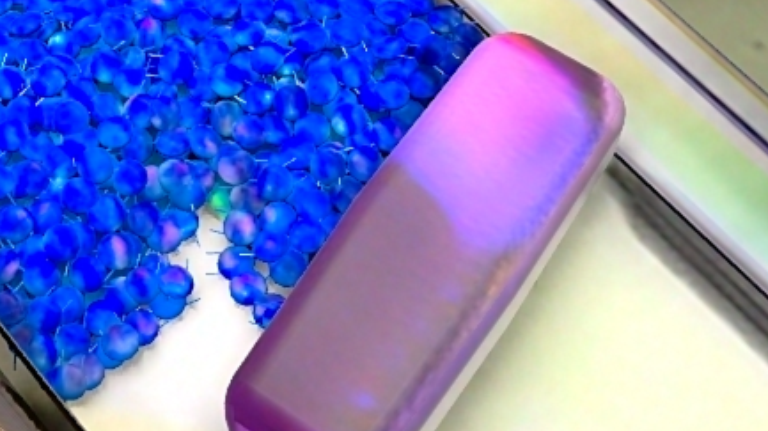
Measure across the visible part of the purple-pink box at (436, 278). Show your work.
True size ≈ 5.8 cm
Endpoints: (343, 214), (507, 327)
Apparent size = √((507 − 343)² + (327 − 214)²) = 199 px
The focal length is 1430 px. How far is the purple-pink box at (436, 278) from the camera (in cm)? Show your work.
Distance = focal length × true size ÷ apparent size = 1430 × 5.8 ÷ 199 = 41.7 cm
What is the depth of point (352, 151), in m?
0.46
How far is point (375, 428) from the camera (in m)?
0.38
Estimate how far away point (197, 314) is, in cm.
45.1
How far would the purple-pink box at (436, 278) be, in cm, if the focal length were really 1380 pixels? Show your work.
Distance = focal length × true size ÷ apparent size = 1380 × 5.8 ÷ 199 = 40.2 cm
